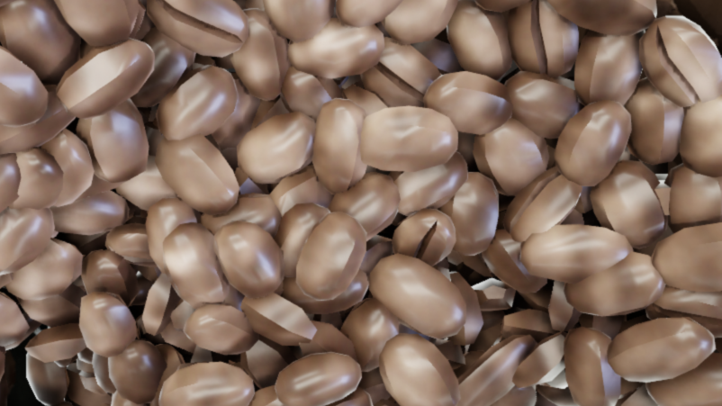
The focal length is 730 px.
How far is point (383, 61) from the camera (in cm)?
8.3
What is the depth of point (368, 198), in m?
0.084
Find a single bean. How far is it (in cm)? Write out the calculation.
Position in the image: (339, 374)
Edge pixels: (276, 393), (359, 365)
Span in the image = √((359 − 276)² + (393 − 365)²) = 88 px
Real span ≈ 1.0 cm
Distance from the camera = focal length × real span ÷ span in the image = 730 × 1.0 ÷ 88 = 8.3 cm
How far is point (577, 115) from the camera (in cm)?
7.9
